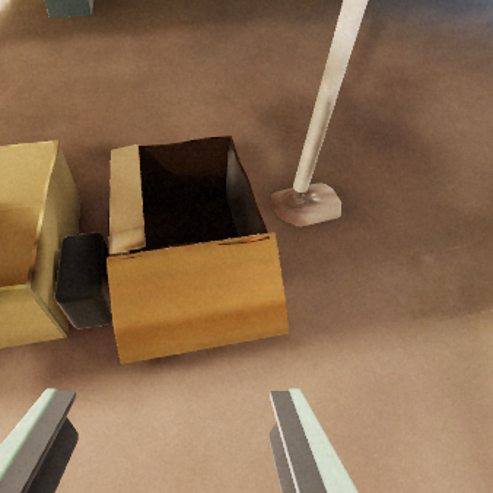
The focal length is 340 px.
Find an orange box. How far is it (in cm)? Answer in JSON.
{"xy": [199, 216], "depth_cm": 78.3}
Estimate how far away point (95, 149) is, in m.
0.959
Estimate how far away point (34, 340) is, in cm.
58.8
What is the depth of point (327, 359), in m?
0.575
